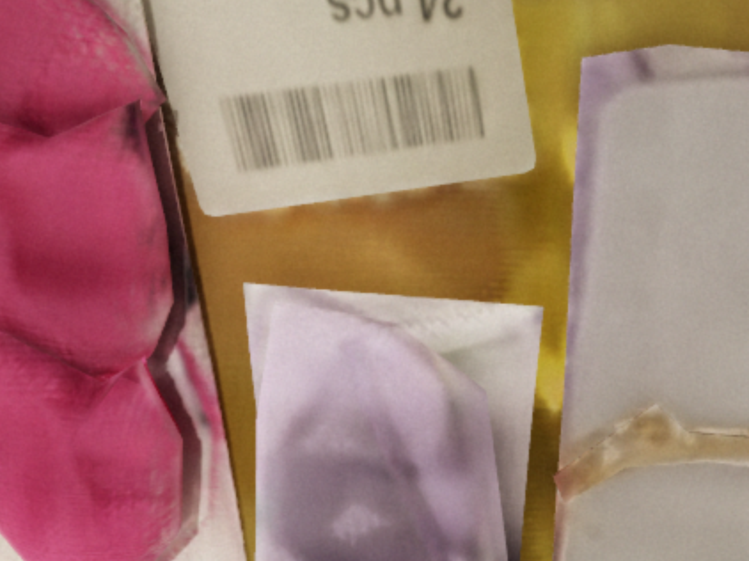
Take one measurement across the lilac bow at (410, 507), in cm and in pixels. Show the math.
True size ≈ 3.5 cm
Endpoints: (255, 495), (523, 517)
Size in the image = √((523 - 255)² + (517 - 495)²) = 269 px
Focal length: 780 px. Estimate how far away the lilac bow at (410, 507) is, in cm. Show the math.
Depth = focal length × true size / size in the image = 780 × 3.5 / 269 = 10.1 cm
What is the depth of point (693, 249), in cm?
11.6
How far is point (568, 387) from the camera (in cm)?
12.4
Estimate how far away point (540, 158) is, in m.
0.11
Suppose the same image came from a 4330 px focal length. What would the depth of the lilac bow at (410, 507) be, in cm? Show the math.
Depth = focal length × true size / size in the image = 4330 × 3.5 / 269 = 56.3 cm
